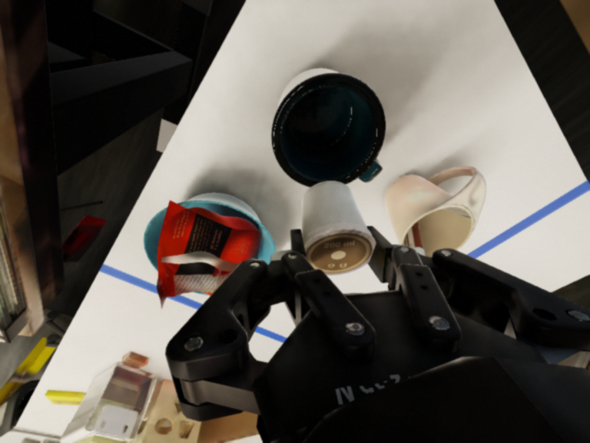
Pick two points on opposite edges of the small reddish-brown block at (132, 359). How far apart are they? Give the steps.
Actual size ≈ 5.8 cm
Edge pixels: (123, 356), (146, 364)
Size in pixels = √((146 − 123)² + (364 − 356)²) = 24 px
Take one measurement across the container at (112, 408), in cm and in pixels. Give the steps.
Actual size ≈ 16.1 cm
Edge pixels: (83, 398), (141, 422)
Size in pixels = √((141 − 83)² + (422 − 398)²) = 63 px
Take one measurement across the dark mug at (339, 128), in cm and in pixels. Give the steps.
Actual size ≈ 10.1 cm
Edge pixels: (271, 128), (385, 128)
Size in pixels = 385 − 271 = 114 px
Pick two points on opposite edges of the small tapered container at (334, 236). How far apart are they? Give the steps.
Actual size ≈ 6.2 cm
Edge pixels: (310, 186), (351, 271)
Size in pixels = √((351 − 310)² + (271 − 186)²) = 94 px
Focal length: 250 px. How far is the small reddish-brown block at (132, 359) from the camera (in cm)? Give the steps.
Distance = focal length × actual size ÷ size in pixels = 250 × 5.8 ÷ 24 = 60.4 cm
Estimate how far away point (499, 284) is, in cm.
9.9
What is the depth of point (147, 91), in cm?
54.8
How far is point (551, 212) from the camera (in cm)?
40.7
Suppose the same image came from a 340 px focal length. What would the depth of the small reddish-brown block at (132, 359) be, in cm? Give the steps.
Distance = focal length × actual size ÷ size in pixels = 340 × 5.8 ÷ 24 = 82.2 cm
